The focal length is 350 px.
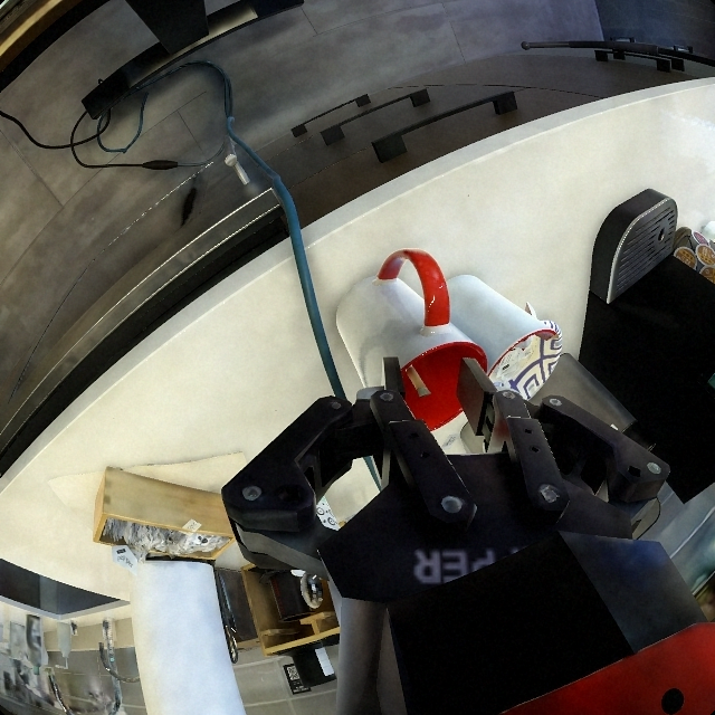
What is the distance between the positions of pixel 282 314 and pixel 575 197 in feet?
1.13

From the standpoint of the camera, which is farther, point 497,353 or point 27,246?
point 27,246

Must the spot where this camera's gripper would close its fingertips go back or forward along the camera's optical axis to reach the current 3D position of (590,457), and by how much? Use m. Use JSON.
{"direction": "back", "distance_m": 0.068}

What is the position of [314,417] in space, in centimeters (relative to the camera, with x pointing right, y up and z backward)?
(-1.4, -1.9, -11.1)

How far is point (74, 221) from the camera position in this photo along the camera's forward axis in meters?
0.77

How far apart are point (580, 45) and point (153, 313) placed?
3.824ft

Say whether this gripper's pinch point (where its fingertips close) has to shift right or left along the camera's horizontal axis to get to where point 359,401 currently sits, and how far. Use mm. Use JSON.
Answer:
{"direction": "left", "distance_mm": 34}

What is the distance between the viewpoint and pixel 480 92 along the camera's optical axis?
0.44m

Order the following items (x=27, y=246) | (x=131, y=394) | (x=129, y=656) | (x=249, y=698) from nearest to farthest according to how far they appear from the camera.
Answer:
(x=131, y=394), (x=249, y=698), (x=129, y=656), (x=27, y=246)

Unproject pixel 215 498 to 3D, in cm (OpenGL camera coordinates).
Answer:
(-18.3, -18.1, -39.4)

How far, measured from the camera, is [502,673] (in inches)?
1.11

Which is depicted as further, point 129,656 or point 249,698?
point 129,656

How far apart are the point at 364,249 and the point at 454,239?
8.8 cm

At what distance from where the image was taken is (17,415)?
0.897 feet

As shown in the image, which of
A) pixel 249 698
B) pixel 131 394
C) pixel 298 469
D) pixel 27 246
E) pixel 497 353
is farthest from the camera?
pixel 27 246

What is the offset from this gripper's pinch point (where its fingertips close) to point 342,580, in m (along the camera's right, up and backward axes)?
(-0.038, -0.037, 0.109)

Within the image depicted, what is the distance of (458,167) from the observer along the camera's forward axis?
0.822ft

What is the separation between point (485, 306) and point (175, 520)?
393 millimetres

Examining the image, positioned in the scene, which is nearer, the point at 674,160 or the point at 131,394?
the point at 131,394

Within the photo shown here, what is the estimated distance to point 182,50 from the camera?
1.702ft

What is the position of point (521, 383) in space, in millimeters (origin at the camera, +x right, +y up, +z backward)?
(238, -38, -466)

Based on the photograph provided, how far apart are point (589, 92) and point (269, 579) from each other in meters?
1.02

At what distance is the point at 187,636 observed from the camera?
0.32 metres

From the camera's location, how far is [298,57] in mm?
730

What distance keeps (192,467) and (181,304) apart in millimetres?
191

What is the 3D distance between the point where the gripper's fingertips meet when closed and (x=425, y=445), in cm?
8.3

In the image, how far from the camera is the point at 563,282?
15.36 inches
